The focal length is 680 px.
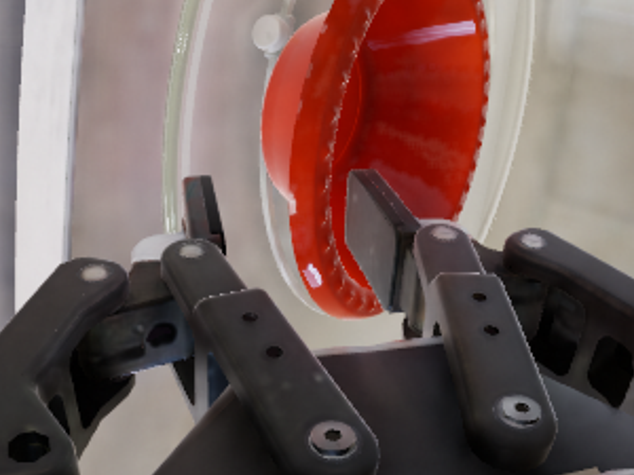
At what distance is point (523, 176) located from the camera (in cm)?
53.9

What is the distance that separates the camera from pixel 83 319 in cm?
10.7

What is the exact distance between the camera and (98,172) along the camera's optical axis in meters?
0.217

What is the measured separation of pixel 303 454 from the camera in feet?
0.253

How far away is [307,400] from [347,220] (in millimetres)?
98

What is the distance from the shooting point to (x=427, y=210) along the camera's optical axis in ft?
0.988

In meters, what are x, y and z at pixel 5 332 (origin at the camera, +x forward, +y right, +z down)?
(0.098, -0.049, 0.016)

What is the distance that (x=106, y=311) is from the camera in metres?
0.112

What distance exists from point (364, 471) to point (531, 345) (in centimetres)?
7.8

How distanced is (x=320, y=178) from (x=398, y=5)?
10.6cm

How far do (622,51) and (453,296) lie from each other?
1.486 ft

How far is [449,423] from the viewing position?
91 mm

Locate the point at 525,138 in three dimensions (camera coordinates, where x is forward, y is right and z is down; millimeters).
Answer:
(532, 171, -78)

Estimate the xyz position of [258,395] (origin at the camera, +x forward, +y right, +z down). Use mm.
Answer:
(86, -7, 21)

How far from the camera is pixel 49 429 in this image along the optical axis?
0.081 m

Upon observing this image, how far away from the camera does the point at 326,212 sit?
20.4 cm

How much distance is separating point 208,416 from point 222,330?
1.3 cm
